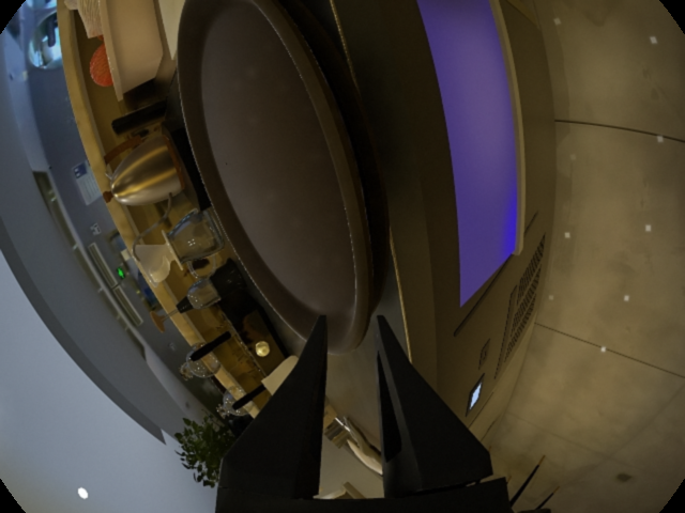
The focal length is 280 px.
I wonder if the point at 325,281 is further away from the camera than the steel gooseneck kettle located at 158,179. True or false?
false
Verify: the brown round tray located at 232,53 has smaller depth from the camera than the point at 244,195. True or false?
true
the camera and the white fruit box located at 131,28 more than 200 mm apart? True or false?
true
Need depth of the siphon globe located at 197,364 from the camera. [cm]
58.7 cm
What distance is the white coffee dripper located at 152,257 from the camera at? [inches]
19.2 in
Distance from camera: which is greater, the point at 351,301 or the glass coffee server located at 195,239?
the glass coffee server located at 195,239
